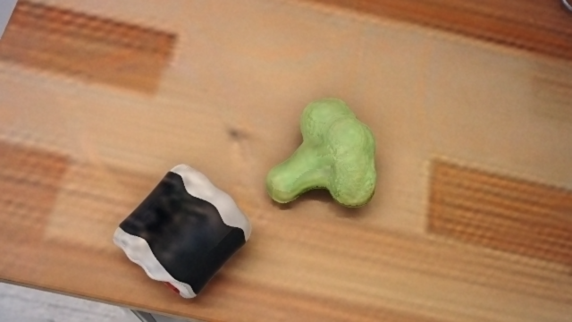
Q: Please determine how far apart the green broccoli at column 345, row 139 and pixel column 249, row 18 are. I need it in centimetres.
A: 7.8 centimetres.
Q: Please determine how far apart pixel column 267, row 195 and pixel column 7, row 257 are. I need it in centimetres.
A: 8.9 centimetres.
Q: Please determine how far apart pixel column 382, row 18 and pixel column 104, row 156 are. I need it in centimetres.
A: 12.7 centimetres.
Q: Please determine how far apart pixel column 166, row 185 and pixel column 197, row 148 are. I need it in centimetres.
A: 3.9 centimetres.
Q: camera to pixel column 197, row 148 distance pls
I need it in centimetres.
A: 21.1 centimetres.
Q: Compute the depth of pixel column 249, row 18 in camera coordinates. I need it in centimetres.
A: 23.5 centimetres.
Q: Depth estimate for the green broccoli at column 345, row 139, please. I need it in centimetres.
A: 18.7 centimetres.
